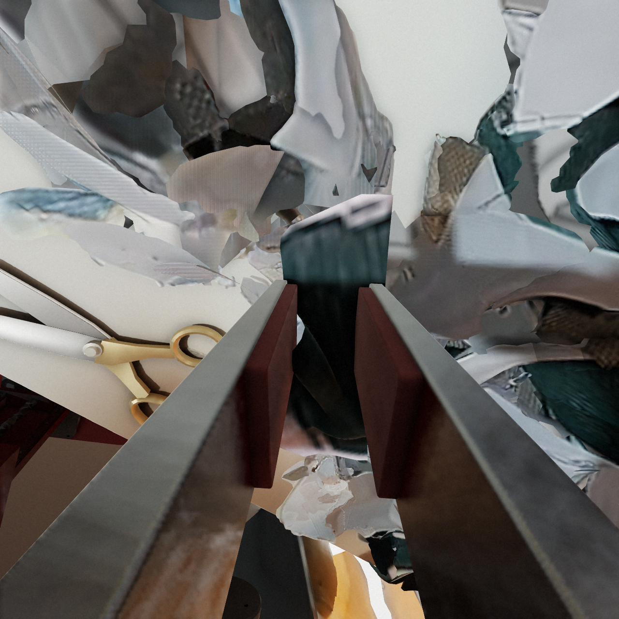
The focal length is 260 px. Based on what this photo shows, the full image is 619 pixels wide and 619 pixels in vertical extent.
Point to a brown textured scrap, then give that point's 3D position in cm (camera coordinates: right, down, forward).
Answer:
(447, 161), at (11.4, -12.2, 21.4)

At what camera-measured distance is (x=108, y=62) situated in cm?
9.1

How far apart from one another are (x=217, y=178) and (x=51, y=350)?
18.1cm

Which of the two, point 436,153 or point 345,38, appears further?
point 436,153

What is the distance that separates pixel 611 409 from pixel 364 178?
0.786 ft

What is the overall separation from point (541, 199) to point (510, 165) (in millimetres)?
39

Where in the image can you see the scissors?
(97, 346)

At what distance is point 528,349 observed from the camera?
0.206 m

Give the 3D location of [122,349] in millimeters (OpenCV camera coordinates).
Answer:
(-138, 29, 192)

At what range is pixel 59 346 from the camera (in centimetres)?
18.1

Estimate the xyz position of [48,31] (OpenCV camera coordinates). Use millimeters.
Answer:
(-98, -105, 98)

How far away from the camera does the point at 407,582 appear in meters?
0.348

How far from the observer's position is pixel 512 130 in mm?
203

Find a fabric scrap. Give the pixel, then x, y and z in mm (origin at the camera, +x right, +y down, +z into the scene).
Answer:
(509, 354), at (163, 37, 213)

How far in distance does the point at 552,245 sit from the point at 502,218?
4.1 centimetres

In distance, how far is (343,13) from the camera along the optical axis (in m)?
0.155

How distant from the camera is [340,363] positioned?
75 mm

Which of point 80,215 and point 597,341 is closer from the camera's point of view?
point 80,215

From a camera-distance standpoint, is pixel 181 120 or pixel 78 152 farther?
pixel 181 120

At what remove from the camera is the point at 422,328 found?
0.045m
